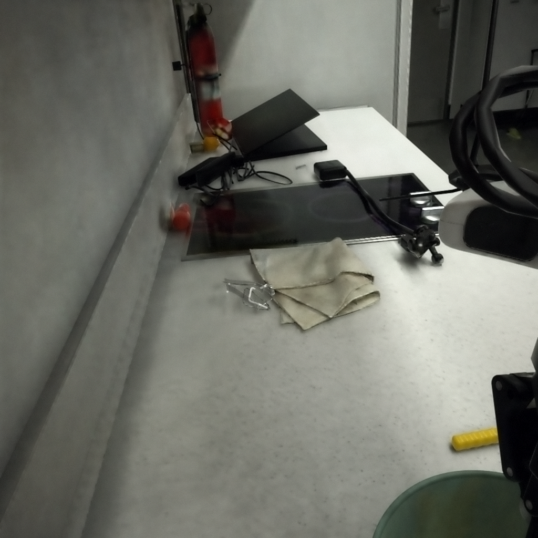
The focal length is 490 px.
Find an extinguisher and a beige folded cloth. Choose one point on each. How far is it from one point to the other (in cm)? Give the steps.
Extinguisher: pixel (204, 83), depth ≈ 141.7 cm
Beige folded cloth: pixel (350, 288), depth ≈ 68.8 cm
Offset in the image plane ≈ 63.8 cm
Depth offset = 141.7 - 68.8 = 72.9 cm
Total distance = √(offset in the image plane² + depth offset²) = √(63.8² + 72.9²) = 96.9 cm
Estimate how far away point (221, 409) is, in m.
0.54
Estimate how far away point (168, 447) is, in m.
0.50
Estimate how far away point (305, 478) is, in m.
0.46
